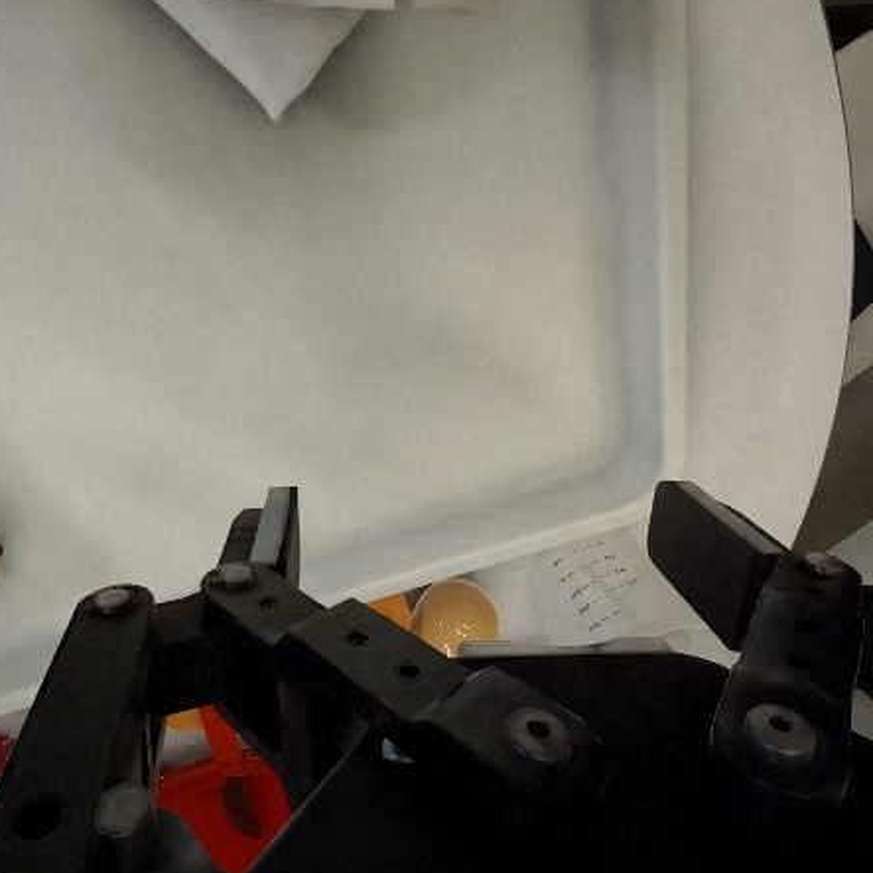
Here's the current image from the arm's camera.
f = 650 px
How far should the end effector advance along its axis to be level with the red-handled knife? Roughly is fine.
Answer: Approximately 12 cm.
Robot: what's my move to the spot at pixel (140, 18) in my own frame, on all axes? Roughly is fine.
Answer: 10 cm to the left, 13 cm up and 10 cm forward, gripper frame.
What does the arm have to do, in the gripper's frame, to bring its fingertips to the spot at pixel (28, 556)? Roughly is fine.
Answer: 18 cm to the left, 9 cm down and 13 cm forward.
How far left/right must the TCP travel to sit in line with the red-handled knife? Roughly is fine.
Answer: 9 cm to the left, more or less.
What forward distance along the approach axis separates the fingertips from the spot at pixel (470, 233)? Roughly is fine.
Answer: Roughly 13 cm ahead of the tips.
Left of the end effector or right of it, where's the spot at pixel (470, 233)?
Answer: That's right.
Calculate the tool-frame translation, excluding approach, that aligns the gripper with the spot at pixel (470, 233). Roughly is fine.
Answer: Aligning the claw with the spot at pixel (470, 233) in gripper coordinates takes 2 cm to the right and 6 cm up.
